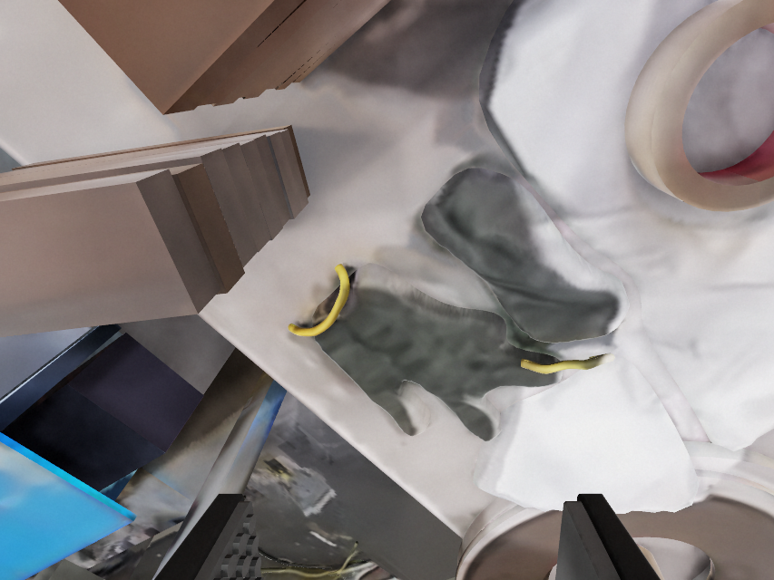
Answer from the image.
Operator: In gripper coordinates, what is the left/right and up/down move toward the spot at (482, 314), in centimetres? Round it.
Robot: Right by 5 centimeters / down by 3 centimeters
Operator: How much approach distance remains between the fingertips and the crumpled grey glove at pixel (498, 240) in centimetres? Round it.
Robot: Roughly 19 centimeters
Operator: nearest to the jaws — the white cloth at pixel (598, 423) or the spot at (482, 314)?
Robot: The spot at (482, 314)
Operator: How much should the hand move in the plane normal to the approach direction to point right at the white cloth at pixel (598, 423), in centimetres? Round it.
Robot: Right by 16 centimeters / down by 14 centimeters
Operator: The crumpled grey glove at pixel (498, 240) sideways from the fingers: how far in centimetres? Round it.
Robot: Right by 5 centimeters
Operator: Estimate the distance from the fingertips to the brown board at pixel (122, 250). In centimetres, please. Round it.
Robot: Roughly 12 centimeters
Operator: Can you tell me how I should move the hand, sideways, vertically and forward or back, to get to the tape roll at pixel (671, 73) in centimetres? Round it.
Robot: Right by 13 centimeters / up by 12 centimeters / forward by 16 centimeters
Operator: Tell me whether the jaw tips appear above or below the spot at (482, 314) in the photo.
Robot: Below
